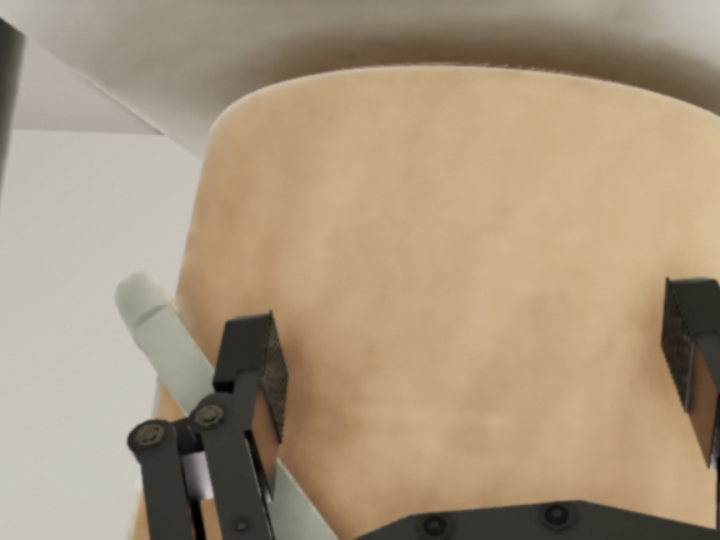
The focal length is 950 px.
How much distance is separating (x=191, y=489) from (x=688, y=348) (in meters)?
0.086

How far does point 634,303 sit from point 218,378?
0.081 m

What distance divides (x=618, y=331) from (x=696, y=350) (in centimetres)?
2.6

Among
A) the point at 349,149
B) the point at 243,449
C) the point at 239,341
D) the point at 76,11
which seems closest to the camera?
the point at 243,449

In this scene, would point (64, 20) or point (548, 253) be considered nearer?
point (548, 253)

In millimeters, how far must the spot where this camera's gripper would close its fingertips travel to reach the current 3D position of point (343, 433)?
32

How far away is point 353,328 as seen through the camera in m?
0.185

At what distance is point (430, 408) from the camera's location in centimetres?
17.8

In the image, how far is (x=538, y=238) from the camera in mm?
183

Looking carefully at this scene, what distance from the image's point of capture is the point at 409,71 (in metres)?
0.196

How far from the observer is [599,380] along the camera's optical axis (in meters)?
0.179

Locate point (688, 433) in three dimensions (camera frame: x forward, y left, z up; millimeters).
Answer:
(185, -64, -32)

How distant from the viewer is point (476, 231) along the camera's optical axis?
7.23 inches

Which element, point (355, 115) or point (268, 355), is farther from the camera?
point (355, 115)

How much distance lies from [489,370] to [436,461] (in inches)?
0.77

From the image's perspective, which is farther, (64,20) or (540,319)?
(64,20)

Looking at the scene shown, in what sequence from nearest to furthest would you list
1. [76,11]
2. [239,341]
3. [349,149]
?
[239,341] → [349,149] → [76,11]

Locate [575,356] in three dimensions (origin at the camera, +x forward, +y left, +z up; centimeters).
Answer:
(17.9, -4.1, -1.6)

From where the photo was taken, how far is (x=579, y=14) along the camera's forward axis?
191mm

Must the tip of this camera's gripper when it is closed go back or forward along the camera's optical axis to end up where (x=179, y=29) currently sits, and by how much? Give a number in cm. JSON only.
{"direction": "forward", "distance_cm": 4.3}

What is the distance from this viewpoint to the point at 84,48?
0.243m

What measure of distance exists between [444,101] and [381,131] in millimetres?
14

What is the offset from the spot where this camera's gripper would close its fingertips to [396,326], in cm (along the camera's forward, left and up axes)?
(0.2, 1.4, -0.2)

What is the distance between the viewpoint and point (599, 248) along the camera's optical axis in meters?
0.184

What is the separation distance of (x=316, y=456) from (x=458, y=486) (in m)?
0.028

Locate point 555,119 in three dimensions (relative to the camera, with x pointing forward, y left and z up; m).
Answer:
(0.188, -0.039, 0.030)

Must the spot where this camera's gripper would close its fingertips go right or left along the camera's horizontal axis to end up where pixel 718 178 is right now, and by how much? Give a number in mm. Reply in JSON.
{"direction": "right", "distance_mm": 55}
